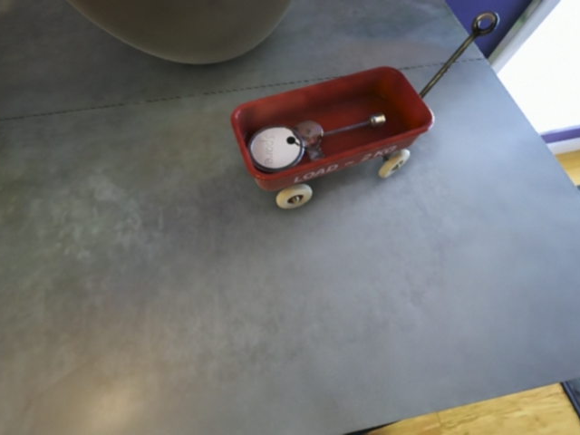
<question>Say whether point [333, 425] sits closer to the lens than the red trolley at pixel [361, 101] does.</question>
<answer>yes</answer>
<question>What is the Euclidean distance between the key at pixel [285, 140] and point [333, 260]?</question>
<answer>around 7.3cm</answer>
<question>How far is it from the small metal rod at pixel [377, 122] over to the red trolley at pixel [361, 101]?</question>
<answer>around 2.3cm</answer>
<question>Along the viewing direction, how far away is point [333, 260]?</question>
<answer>around 13.9cm</answer>
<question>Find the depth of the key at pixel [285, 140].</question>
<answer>around 13.7cm</answer>
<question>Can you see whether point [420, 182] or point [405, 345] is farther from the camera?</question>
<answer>point [420, 182]</answer>
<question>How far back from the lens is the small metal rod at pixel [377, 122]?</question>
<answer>around 13.7cm</answer>
